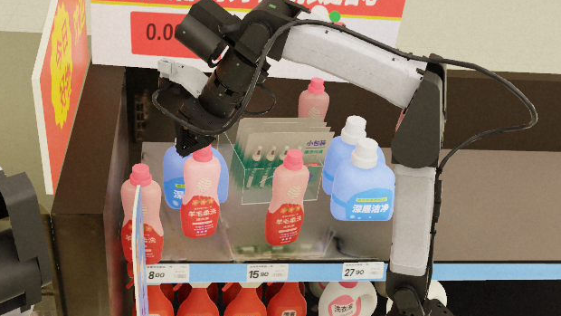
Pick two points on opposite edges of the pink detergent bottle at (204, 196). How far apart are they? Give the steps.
Real size ≈ 6.5 cm
Endpoints: (183, 196), (217, 197)
Apparent size = √((217 − 183)² + (197 − 196)²) = 34 px
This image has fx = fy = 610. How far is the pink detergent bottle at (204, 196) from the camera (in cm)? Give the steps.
Depth = focal length × real size ÷ apparent size = 610 × 6.5 ÷ 34 = 116.6 cm
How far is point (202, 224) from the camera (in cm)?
117.9
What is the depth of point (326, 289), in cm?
135.5
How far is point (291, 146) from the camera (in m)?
1.238
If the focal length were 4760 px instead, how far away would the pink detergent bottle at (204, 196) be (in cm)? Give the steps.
Depth = focal length × real size ÷ apparent size = 4760 × 6.5 ÷ 34 = 910.0 cm
